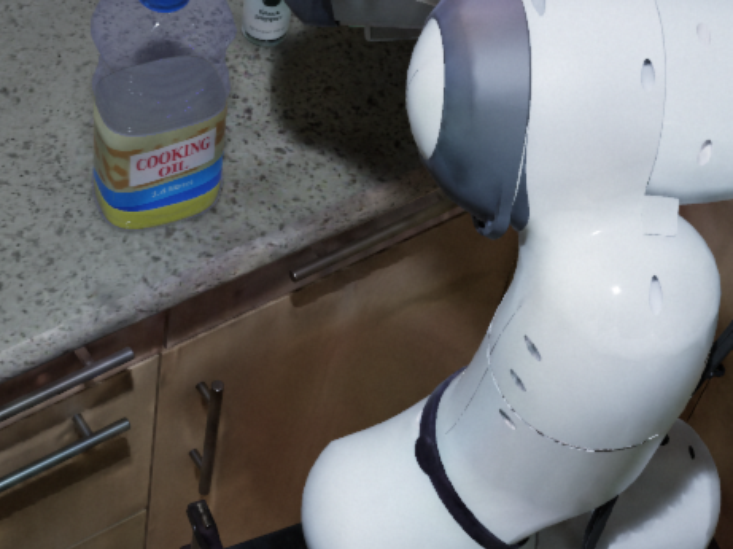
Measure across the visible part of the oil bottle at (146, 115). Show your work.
Real span ≈ 10.4 cm
Edges: (93, 115), (226, 115)
Span in the image = 226 − 93 = 133 px
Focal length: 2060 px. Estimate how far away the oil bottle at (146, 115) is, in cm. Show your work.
Distance = focal length × real span ÷ span in the image = 2060 × 10.4 ÷ 133 = 161.1 cm
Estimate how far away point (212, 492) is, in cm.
213.6
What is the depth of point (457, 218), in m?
1.932
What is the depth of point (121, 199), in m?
1.652
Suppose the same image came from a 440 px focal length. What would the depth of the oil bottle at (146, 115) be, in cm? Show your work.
Distance = focal length × real span ÷ span in the image = 440 × 10.4 ÷ 133 = 34.4 cm
